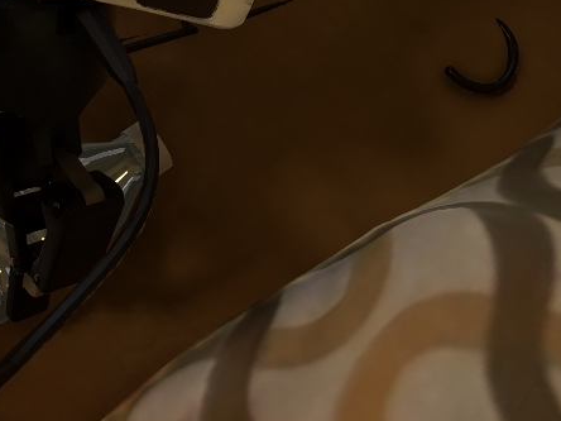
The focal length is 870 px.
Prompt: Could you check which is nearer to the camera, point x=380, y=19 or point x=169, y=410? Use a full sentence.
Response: When point x=380, y=19 and point x=169, y=410 are compared by distance to the camera, the closer is point x=169, y=410.

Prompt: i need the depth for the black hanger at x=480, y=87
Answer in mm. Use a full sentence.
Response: The estimated depth of the black hanger at x=480, y=87 from the camera is 540mm.

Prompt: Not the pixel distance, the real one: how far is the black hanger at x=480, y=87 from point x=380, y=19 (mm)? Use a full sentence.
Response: Measured point to point, the black hanger at x=480, y=87 and point x=380, y=19 are 74mm apart.

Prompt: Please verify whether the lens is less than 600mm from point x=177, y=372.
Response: yes

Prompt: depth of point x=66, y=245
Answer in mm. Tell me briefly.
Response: The depth of point x=66, y=245 is 349mm.

